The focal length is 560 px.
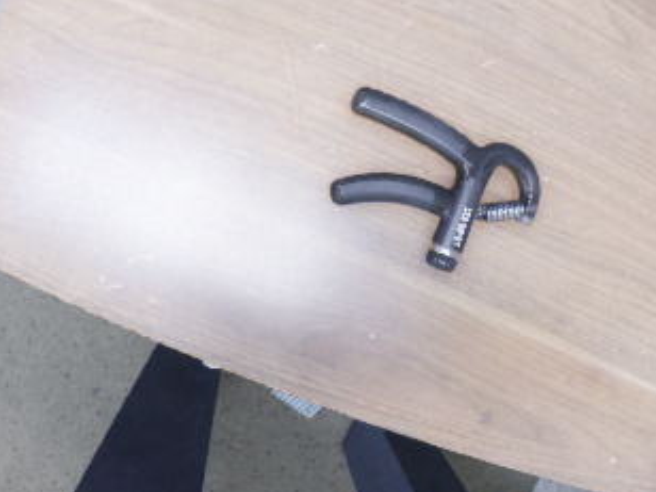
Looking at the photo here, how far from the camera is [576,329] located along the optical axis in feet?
1.403

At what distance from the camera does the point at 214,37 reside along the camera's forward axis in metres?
0.364

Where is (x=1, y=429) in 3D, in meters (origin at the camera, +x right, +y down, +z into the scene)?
(-0.832, 0.484, 1.217)

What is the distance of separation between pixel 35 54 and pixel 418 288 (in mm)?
328

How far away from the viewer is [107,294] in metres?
0.374

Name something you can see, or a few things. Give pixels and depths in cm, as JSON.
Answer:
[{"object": "black grip strengthener", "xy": [444, 250], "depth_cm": 38.1}]

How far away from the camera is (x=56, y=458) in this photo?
1246 mm

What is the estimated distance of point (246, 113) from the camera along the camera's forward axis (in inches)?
14.69

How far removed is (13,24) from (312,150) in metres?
0.241

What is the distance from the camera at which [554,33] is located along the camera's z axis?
1.302 feet

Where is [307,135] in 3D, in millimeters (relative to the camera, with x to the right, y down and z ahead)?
(-13, -76, 381)

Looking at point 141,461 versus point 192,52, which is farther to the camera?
point 141,461

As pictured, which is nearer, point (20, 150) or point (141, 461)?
point (20, 150)

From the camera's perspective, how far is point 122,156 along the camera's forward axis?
1.196 ft

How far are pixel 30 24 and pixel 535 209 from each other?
1.288ft

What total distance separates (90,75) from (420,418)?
1.160 feet

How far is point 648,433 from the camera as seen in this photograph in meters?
0.455
